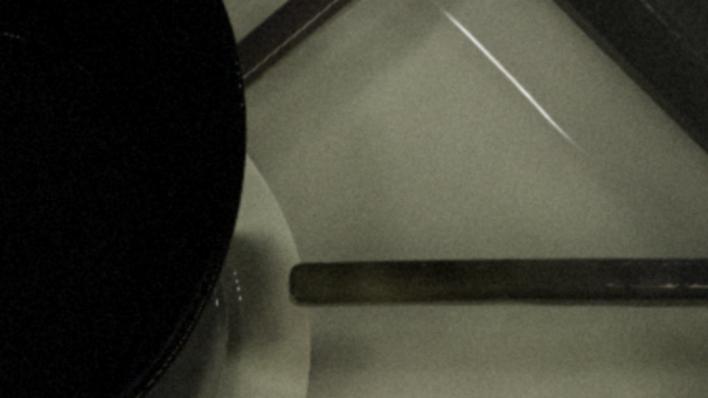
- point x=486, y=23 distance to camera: 57 centimetres
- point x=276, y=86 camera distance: 57 centimetres
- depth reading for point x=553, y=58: 56 centimetres
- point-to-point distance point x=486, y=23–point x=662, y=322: 6 centimetres
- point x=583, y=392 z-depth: 55 centimetres
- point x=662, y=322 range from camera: 55 centimetres
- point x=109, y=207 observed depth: 51 centimetres
